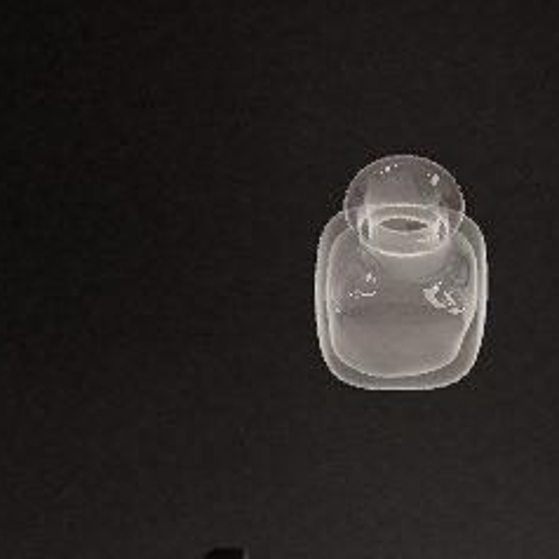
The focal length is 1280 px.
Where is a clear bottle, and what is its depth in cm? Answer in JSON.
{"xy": [430, 271], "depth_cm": 11.6}
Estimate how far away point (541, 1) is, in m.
0.103
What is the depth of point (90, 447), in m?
0.168
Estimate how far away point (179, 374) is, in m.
0.152
